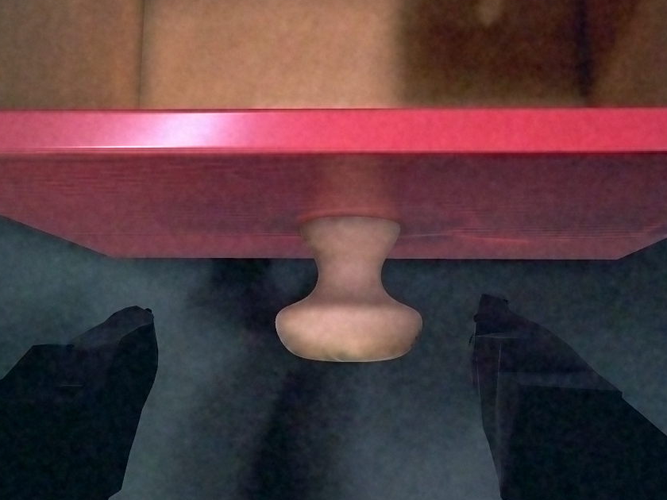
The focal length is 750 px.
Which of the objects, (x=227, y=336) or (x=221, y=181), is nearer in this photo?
(x=221, y=181)

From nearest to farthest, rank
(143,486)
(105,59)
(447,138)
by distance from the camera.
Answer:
(447,138), (105,59), (143,486)

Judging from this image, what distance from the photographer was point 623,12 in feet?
0.490

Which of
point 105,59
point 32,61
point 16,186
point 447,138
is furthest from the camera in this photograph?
point 105,59

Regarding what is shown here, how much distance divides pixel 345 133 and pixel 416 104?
96mm

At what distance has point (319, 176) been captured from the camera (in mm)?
99

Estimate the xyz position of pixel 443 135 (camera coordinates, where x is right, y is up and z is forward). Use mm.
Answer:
(13, 13, 87)

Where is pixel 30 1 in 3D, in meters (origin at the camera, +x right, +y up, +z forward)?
(-0.051, 0.042, 0.128)

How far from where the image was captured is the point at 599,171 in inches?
3.71

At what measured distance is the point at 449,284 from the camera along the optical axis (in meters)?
0.185

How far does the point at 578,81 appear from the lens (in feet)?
0.581

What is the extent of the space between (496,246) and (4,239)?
0.407 ft

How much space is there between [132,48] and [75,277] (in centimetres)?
5.9

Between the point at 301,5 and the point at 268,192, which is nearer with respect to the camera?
the point at 268,192

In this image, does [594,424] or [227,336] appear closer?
[594,424]

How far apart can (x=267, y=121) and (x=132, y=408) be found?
0.056m

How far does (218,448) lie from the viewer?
0.600ft

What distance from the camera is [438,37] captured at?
0.181 meters

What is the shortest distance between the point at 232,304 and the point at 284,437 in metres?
0.035

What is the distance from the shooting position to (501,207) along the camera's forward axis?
11.7cm

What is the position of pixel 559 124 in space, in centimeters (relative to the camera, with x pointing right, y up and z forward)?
(2.6, 1.5, 8.6)

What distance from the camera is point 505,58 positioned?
0.588ft

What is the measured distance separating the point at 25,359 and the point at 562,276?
0.126 meters
